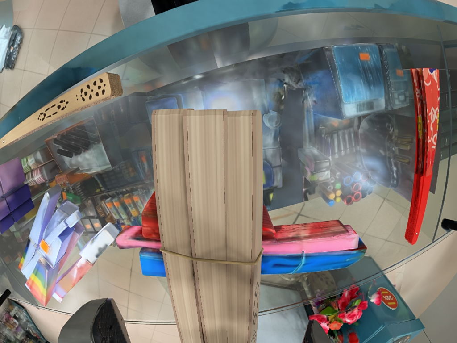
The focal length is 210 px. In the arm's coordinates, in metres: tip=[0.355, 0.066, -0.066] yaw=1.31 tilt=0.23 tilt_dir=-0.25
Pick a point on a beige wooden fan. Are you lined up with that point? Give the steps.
Beige wooden fan: pixel (65, 106)
Going straight down, the gripper lands at: (215, 285)
Offset right in the picture ≈ -0.139 m
Offset up in the picture ≈ 0.120 m
Picture right, in the arm's axes = (cos(yaw), sin(yaw)) = (cos(1.31), sin(1.31)) = (0.258, 0.966)
Picture up, in the arm's axes = (-sin(yaw), cos(yaw)) = (-0.966, 0.258)
Move = offset right × picture right + offset up × picture up = -0.139 × (0.258, 0.966) + 0.120 × (-0.966, 0.258) = (-0.152, -0.103) m
New position = tip + move = (0.355, 0.066) + (-0.152, -0.103) = (0.203, -0.037) m
Length of the move = √((-0.152)² + (-0.103)²) = 0.184 m
Lined up (within 0.02 m)? 0.184 ≥ 0.02, so no
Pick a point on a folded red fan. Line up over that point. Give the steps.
Folded red fan: pixel (424, 156)
Going straight down, the gripper lands at: (215, 285)
Offset right in the picture ≈ 0.241 m
Offset up in the picture ≈ 0.071 m
Picture right, in the arm's axes = (cos(yaw), sin(yaw)) = (cos(1.31), sin(1.31)) = (0.258, 0.966)
Picture up, in the arm's axes = (-sin(yaw), cos(yaw)) = (-0.966, 0.258)
Move = offset right × picture right + offset up × picture up = 0.241 × (0.258, 0.966) + 0.071 × (-0.966, 0.258) = (-0.006, 0.251) m
New position = tip + move = (0.355, 0.066) + (-0.006, 0.251) = (0.349, 0.317) m
Length of the move = √((-0.006)² + 0.251²) = 0.251 m
Lined up before the move (within 0.02 m)? 0.251 ≥ 0.02, so no
